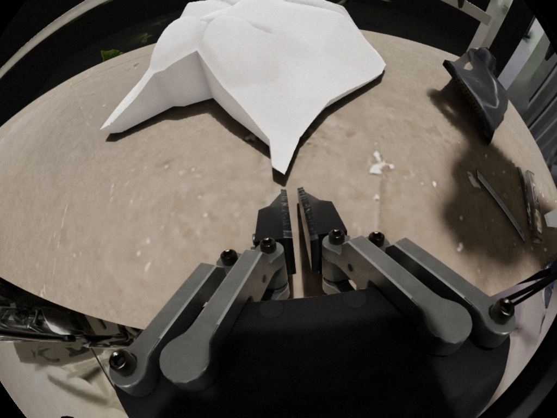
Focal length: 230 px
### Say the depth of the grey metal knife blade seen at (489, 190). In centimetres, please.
Its depth is about 14.0 centimetres.

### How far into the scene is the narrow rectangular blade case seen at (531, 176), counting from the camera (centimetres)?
Maybe 14.2 centimetres.

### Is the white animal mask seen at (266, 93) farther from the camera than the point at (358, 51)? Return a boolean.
false

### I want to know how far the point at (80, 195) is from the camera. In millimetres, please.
About 146 millimetres from the camera.

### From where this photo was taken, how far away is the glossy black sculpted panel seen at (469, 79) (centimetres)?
Close to 17.6 centimetres.

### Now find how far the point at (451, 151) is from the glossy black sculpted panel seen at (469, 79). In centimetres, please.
Looks like 13.7 centimetres.

